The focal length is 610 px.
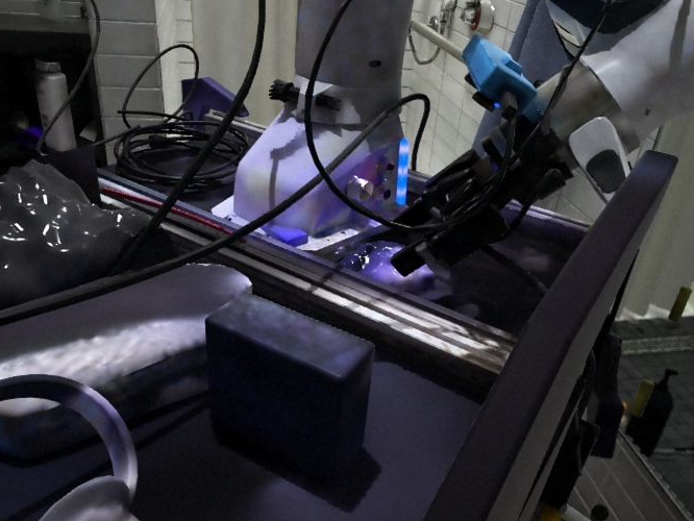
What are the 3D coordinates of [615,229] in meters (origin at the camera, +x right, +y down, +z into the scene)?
(0.134, -0.015, 0.303)

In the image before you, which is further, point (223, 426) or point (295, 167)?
point (295, 167)

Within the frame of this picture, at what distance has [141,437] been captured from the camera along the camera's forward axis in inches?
15.37

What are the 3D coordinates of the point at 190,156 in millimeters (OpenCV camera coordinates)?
(-209, -138, 820)

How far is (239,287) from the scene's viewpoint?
490mm

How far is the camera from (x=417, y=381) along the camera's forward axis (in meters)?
0.456

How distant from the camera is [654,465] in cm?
116.6

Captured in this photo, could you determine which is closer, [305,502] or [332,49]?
[305,502]

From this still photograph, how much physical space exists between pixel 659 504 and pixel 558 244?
815 mm

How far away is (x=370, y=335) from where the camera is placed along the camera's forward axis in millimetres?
477

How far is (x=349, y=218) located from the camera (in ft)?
2.033

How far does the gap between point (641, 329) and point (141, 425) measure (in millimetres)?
1071

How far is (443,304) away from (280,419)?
0.231m

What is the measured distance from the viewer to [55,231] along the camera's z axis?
48.8cm

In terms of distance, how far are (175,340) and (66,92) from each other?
4.383 ft

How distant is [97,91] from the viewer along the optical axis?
59.79 inches

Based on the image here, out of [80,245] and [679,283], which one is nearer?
[80,245]

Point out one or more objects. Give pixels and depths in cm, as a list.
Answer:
- small box (307, 387): 34.0 cm
